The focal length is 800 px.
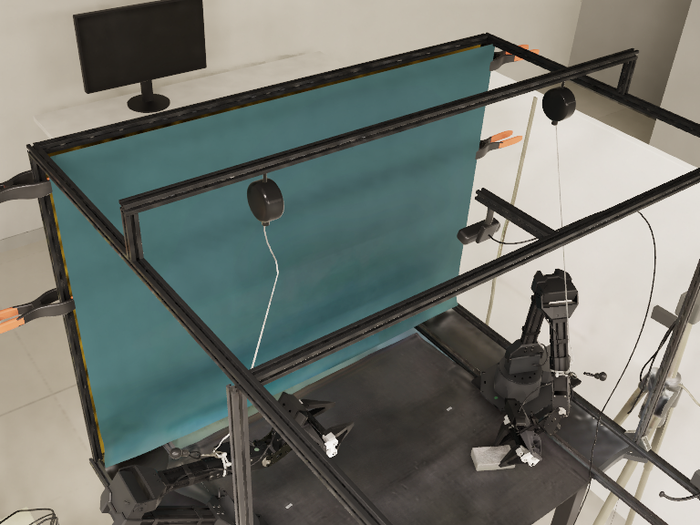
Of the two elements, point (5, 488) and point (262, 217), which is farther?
point (5, 488)

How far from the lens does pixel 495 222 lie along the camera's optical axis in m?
1.474

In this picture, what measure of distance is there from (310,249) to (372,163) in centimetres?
27.4

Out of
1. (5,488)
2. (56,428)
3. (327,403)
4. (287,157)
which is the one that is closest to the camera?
(287,157)

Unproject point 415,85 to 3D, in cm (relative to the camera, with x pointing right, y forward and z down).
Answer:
(16.4, 201.1, -44.7)

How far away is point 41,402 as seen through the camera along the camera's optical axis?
10.465 feet

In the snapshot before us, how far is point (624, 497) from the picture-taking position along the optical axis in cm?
201.7

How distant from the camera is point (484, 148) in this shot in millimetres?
2316

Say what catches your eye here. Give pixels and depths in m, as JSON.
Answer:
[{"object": "white sponge", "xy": [479, 458], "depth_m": 2.082}]

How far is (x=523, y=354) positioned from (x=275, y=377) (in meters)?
1.281

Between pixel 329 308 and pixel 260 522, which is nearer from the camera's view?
pixel 260 522

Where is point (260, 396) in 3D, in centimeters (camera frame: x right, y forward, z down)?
(-11.4, 101.2, 16.9)

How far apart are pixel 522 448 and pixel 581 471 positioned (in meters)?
0.192

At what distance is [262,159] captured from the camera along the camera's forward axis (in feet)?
4.276

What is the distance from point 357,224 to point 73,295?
30.46 inches

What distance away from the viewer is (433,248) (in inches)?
94.81

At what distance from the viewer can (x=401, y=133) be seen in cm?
207.0

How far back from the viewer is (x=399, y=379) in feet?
7.689
